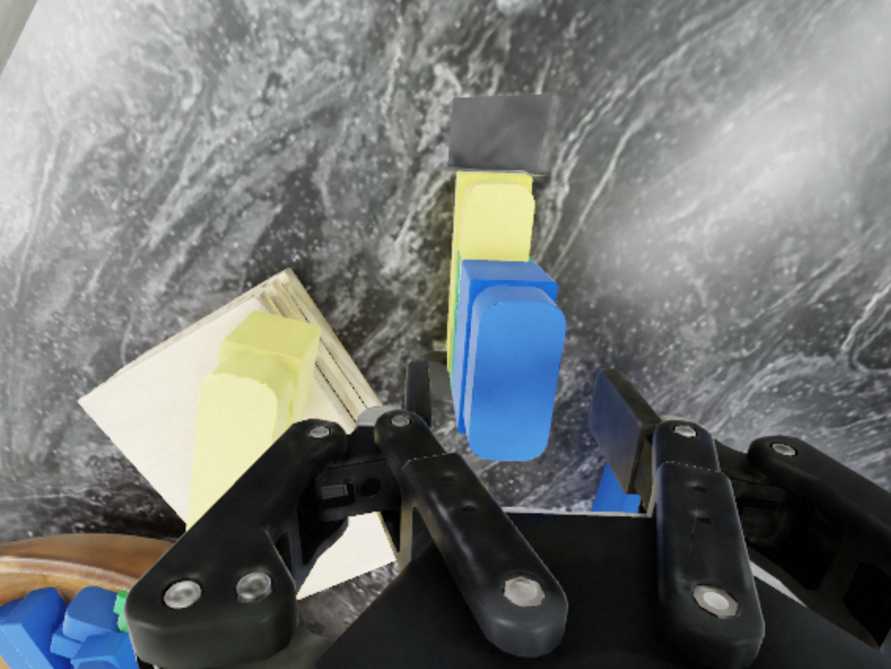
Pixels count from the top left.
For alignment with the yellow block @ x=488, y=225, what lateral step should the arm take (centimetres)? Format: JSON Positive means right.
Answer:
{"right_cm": -0.3}
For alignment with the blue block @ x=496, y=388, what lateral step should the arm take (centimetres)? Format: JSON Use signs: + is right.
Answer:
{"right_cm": -0.3}
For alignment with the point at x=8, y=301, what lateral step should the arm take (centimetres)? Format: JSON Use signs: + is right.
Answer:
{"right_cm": -27.2}
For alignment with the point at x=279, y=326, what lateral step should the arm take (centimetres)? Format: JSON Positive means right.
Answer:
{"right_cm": -9.0}
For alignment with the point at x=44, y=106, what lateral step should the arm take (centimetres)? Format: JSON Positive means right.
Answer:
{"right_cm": -22.0}
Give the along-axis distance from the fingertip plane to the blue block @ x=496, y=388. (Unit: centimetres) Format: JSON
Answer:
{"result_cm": 0.6}
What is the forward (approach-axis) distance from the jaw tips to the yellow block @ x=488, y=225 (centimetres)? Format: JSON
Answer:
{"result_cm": 6.3}
